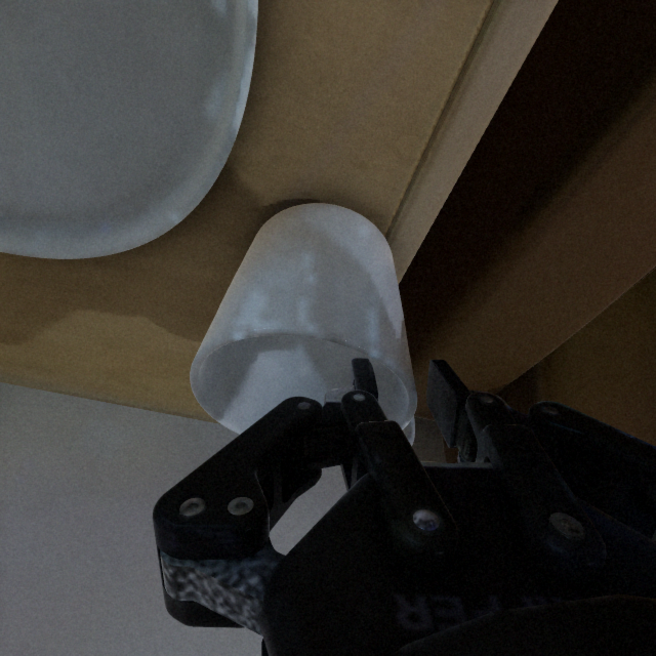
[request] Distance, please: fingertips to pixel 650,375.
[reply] about 36.4 centimeters
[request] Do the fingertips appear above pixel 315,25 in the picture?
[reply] no
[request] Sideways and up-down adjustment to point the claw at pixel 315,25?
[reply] 3.7 centimeters to the left, then 13.9 centimeters up
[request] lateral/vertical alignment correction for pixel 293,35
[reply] 4.5 centimeters to the left, then 13.6 centimeters up
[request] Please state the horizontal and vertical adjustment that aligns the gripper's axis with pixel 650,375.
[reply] 29.5 centimeters to the right, then 8.7 centimeters down
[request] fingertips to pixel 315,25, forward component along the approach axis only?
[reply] about 1.1 centimeters
